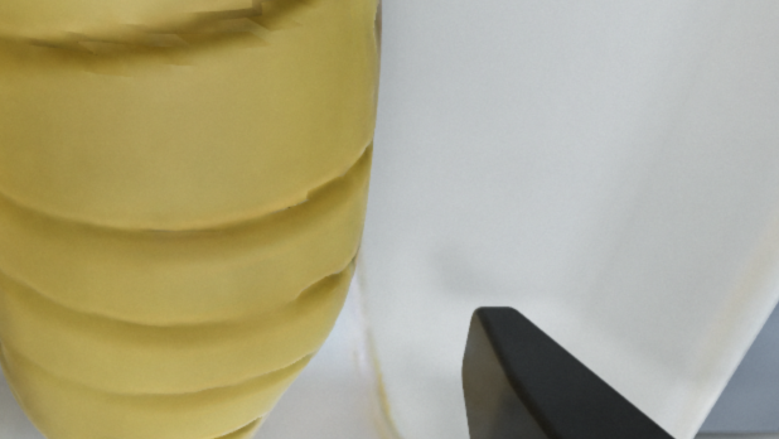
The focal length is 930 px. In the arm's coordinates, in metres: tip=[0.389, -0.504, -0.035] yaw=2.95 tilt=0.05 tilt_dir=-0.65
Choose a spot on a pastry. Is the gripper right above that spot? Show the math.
Pastry: at (100, 29)
Going straight down, the gripper lands at: (212, 284)
Offset right in the picture ~ -0.009 m
Offset up in the picture ~ 0.030 m
Picture right, in the arm's axes = (cos(yaw), sin(yaw)) = (cos(2.95), sin(2.95)) = (-0.982, 0.190)
Picture up, in the arm's axes = (-sin(yaw), cos(yaw)) = (-0.190, -0.982)
Move = offset right * picture right + offset up * picture up = -0.009 * (-0.982, 0.190) + 0.030 * (-0.190, -0.982) = (0.003, -0.031) m
Target = tip + move = (0.389, -0.504) + (0.003, -0.031) = (0.392, -0.535) m
Length of the move = sqrt(0.003**2 + (-0.031)**2) = 0.031 m
Lined up (within 0.02 m)? 0.031 >= 0.02, so no
